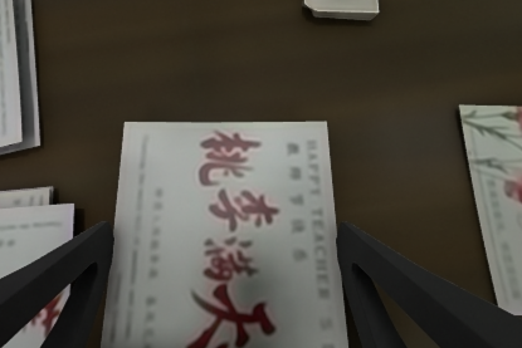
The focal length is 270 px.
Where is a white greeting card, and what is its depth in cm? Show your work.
Pixel: (180, 319)
Endpoints: (109, 272), (340, 271)
Size in the image = √((340 - 109)² + (272 - 271)²) = 231 px
Actual size ≈ 9.1 cm
Distance = focal length · actual size / size in the image = 270 · 9.1 / 231 = 10.6 cm
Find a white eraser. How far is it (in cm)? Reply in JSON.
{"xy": [356, 5], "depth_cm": 16.6}
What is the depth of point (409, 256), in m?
0.140
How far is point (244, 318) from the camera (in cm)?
10.1
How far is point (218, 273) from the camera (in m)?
0.106
